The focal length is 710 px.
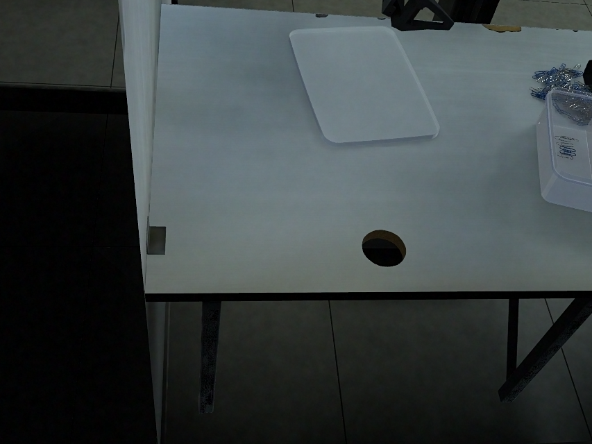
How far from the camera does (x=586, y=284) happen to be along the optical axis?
1009 mm

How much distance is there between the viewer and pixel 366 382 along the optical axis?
169.4 centimetres

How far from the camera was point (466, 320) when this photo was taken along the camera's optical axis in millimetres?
1834

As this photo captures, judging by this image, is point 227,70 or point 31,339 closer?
point 227,70

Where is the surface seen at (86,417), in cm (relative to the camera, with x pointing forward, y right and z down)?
(156.5, -45.9, 42.8)

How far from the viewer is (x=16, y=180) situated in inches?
76.03

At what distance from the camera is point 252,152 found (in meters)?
1.08

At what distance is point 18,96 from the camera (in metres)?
2.04

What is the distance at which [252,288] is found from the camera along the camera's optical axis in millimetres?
937

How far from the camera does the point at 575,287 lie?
1.00 m

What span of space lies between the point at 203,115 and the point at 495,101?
507 millimetres

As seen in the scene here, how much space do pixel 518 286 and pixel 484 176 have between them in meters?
0.20

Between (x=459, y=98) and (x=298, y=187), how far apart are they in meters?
0.37

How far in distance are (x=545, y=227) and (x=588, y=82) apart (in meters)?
0.24

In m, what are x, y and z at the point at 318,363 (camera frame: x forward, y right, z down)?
(1.709, 0.054, 0.343)

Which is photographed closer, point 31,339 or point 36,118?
point 31,339

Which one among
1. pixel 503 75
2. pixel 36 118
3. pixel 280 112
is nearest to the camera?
pixel 280 112
